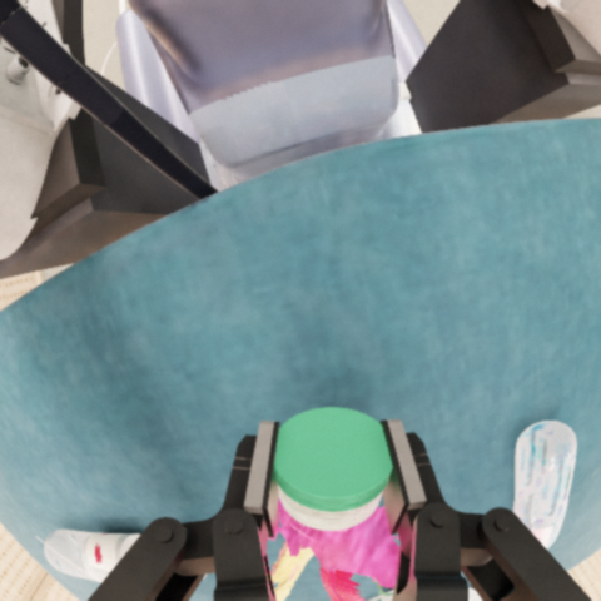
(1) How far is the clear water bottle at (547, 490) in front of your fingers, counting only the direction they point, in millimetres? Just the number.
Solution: 14
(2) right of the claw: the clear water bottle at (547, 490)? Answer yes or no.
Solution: yes
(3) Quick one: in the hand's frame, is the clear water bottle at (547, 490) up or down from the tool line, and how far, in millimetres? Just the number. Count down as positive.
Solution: 102
